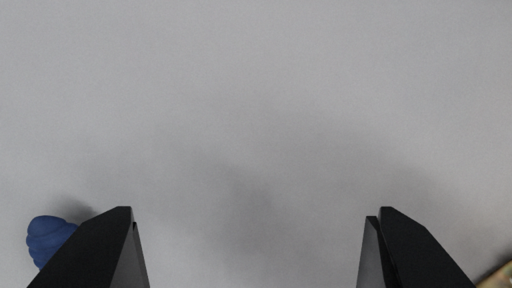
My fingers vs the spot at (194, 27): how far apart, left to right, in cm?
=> Should be 1.7 cm left.
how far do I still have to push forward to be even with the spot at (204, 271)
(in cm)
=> Looks like 4.0 cm.
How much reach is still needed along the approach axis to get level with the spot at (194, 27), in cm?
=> 6.0 cm or so.
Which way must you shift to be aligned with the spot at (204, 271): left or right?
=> Going by the photo, left.
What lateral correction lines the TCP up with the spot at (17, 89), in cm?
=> 7.4 cm left.
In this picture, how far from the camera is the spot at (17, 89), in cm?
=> Roughly 13.8 cm from the viewpoint.
